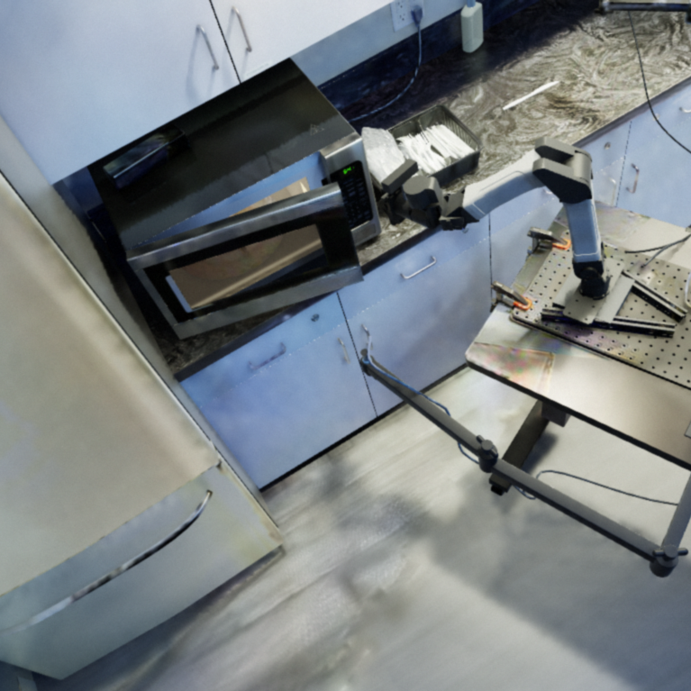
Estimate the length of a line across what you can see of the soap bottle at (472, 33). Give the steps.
Actual size ≈ 13.6 cm
Opposite edges: (471, 7), (473, 51)
Size in pixels = √((473 - 471)² + (51 - 7)²) = 44 px
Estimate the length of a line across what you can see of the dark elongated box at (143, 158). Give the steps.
Actual size ≈ 21.2 cm
Opposite edges: (109, 181), (184, 133)
Size in pixels = √((184 - 109)² + (181 - 133)²) = 89 px
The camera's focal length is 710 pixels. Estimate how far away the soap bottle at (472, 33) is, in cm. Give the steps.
Distance from the camera = focal length · actual size / size in pixels = 710 · 13.6 / 44 = 219.5 cm
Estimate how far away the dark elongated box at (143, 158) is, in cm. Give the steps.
Distance from the camera = focal length · actual size / size in pixels = 710 · 21.2 / 89 = 169.1 cm
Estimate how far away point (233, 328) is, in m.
1.857
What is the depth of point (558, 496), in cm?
104.1
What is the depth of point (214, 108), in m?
1.816
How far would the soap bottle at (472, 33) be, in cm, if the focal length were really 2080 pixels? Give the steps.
Distance from the camera = focal length · actual size / size in pixels = 2080 · 13.6 / 44 = 642.9 cm
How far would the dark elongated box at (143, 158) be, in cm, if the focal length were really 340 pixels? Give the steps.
Distance from the camera = focal length · actual size / size in pixels = 340 · 21.2 / 89 = 81.0 cm
